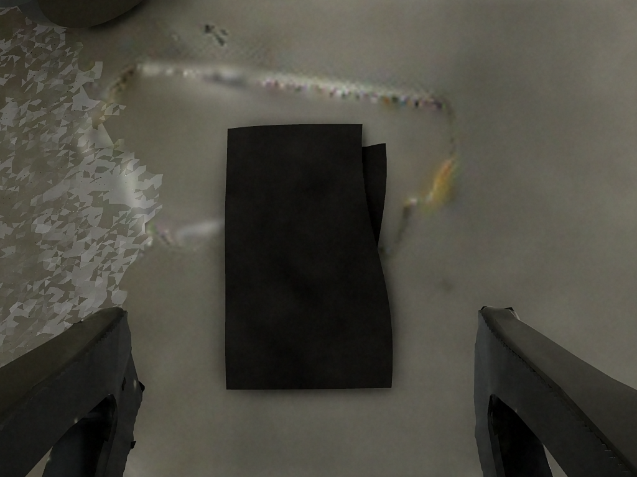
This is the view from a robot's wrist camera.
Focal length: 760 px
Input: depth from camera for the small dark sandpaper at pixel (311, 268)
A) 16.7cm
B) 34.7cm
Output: A)
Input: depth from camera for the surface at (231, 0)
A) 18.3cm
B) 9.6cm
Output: A)
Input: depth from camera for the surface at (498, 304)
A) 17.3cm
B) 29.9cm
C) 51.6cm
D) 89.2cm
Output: A)
